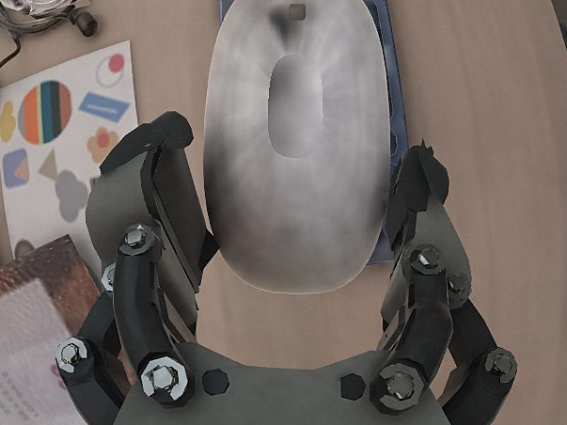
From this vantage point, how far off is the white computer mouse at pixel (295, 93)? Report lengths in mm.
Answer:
110 mm
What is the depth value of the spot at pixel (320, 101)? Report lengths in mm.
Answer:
109 mm
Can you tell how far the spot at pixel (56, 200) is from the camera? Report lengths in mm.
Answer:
271 mm
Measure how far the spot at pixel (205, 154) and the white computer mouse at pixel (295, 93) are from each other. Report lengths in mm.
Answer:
36 mm
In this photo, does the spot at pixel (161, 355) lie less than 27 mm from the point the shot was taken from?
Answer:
No
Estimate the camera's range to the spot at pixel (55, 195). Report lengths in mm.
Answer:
270 mm
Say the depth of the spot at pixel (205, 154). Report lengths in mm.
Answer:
121 mm
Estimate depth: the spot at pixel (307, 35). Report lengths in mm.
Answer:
112 mm
